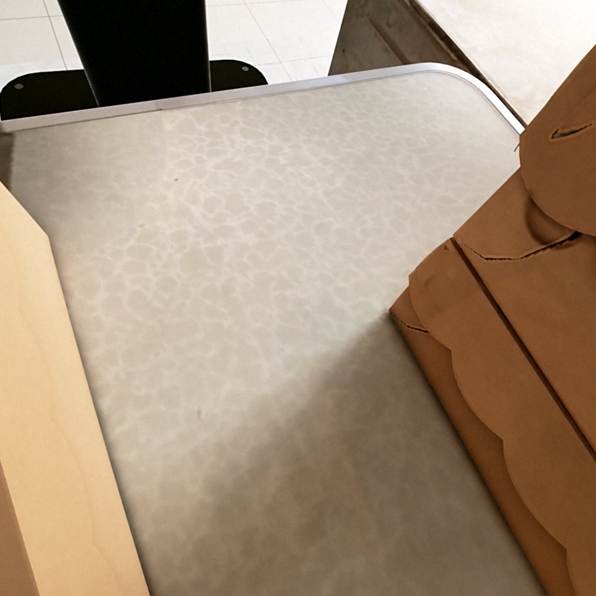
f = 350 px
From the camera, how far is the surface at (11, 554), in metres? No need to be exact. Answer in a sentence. The surface at (11, 554) sits about 0.08 metres away.
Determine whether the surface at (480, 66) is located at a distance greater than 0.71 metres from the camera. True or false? false
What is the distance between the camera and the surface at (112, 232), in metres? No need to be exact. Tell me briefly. Roughly 0.20 metres.
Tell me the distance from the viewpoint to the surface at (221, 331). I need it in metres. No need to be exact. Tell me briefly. About 0.19 metres.
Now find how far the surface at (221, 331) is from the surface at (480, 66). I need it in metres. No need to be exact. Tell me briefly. 0.36 metres or so.
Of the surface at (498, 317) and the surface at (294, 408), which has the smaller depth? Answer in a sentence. It's the surface at (498, 317).
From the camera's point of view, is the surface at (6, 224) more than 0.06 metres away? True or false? true
